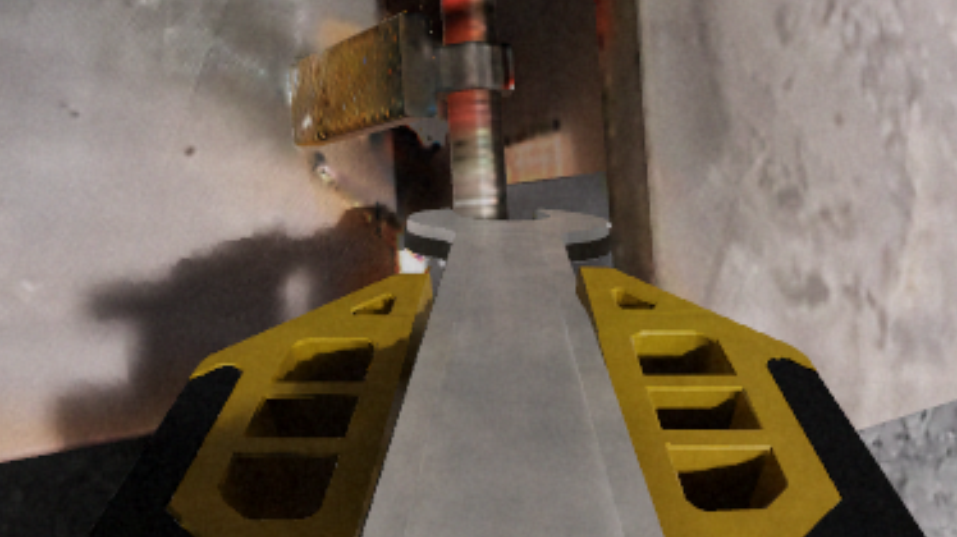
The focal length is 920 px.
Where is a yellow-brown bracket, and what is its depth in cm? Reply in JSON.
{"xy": [379, 98], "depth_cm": 26.0}
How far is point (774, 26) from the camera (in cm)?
20.4
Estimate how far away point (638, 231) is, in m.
0.182
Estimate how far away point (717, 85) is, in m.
0.193
